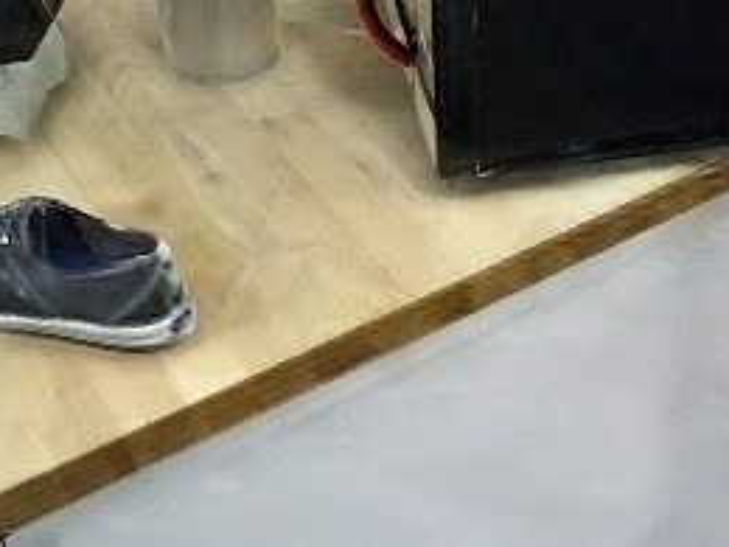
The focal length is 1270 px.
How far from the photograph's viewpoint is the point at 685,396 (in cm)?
117.7

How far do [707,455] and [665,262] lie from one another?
0.302 metres

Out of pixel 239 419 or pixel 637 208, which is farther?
pixel 637 208

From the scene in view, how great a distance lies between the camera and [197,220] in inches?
38.32

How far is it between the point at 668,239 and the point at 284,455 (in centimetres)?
35.8

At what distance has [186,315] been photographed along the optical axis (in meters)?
0.863

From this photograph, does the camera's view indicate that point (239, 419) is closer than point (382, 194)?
Yes

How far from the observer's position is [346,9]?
1197 millimetres

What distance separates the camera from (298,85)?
1103 millimetres

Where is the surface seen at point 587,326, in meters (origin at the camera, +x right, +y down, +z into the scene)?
(0.184, 0.044, 1.040)

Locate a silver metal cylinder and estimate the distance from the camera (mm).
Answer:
[236, 43], 1091 mm

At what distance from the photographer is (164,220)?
0.977 metres

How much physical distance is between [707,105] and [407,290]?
0.873ft

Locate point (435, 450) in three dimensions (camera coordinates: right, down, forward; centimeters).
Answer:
(5.8, 14.1, 102.8)

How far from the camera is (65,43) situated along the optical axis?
3.790 feet

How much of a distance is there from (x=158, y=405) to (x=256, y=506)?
0.160m

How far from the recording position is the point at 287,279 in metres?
0.912

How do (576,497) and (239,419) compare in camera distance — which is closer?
(239,419)
